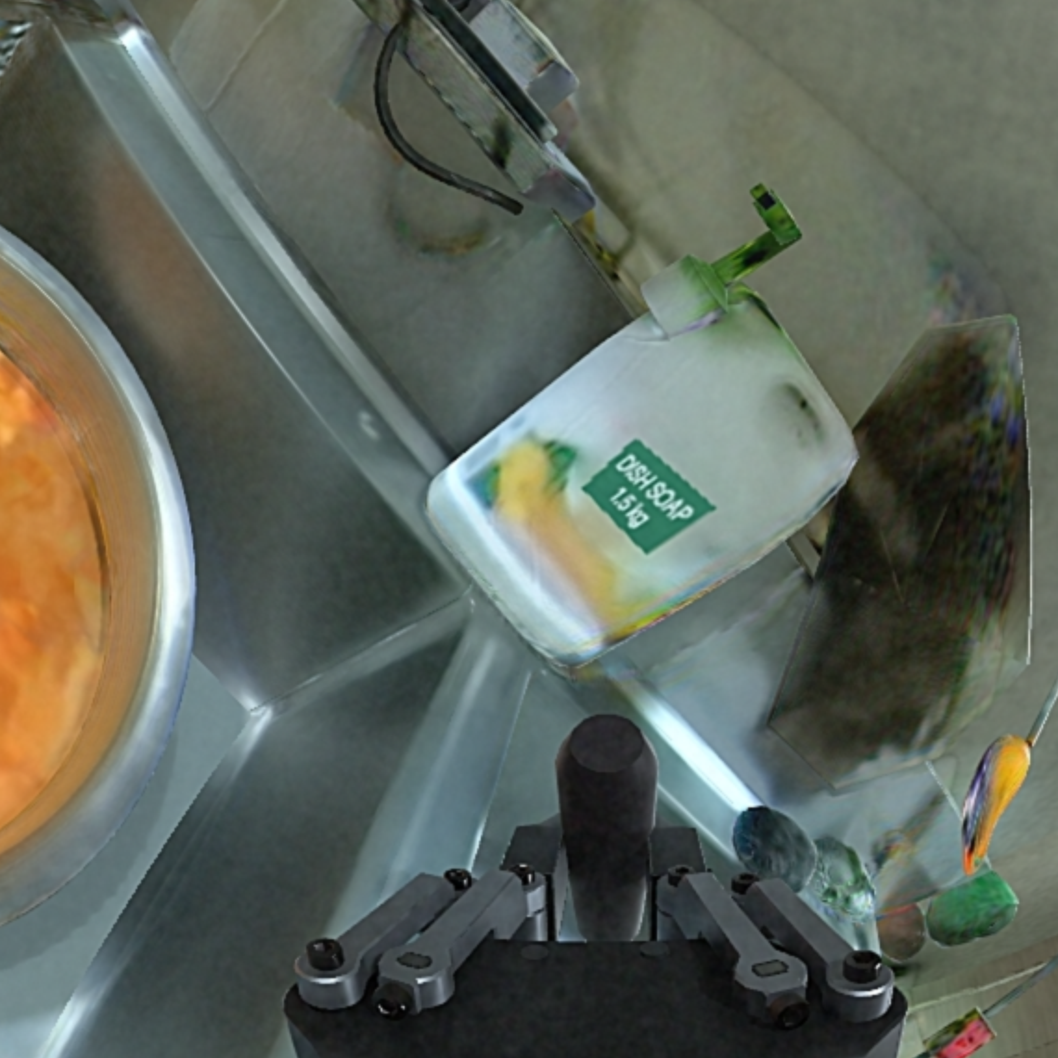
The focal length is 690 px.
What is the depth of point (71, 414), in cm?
32.9
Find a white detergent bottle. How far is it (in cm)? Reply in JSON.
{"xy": [737, 433], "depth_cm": 35.6}
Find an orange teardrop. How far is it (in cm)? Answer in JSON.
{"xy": [993, 793], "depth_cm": 35.2}
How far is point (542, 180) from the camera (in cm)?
35.3
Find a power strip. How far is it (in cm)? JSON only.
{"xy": [511, 138], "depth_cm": 33.4}
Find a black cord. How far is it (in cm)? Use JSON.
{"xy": [381, 97], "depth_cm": 31.1}
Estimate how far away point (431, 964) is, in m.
0.079
